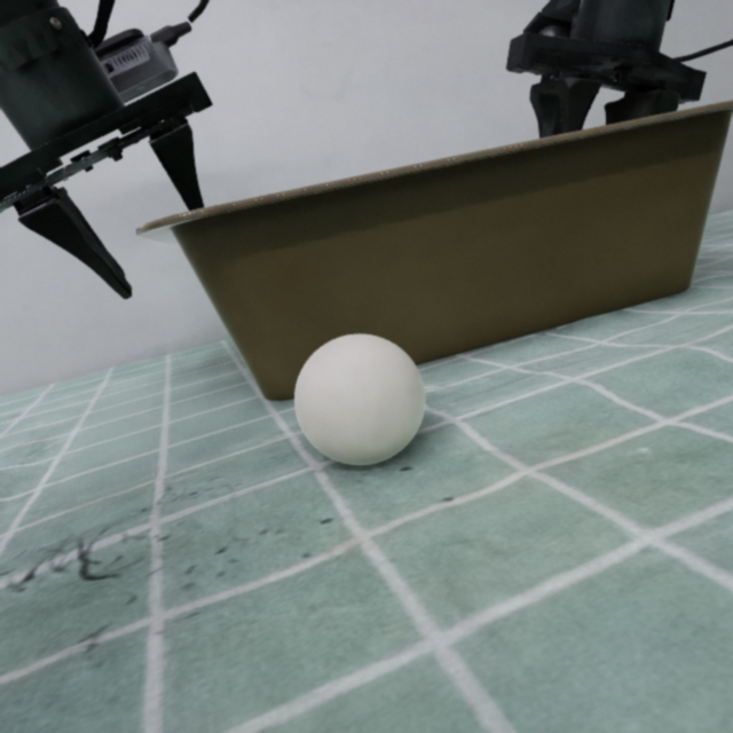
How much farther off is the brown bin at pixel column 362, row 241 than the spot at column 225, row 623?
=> ~5 inches
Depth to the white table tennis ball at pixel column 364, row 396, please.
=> ~6 inches
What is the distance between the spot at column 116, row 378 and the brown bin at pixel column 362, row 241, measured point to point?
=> ~11 inches
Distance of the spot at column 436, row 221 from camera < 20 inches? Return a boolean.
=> true
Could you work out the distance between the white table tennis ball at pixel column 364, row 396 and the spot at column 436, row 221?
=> ~5 inches
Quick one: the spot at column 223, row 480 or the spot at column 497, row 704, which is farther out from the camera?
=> the spot at column 223, row 480
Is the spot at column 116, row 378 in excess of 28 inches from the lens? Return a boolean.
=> false
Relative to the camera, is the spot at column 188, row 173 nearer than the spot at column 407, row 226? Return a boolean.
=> false
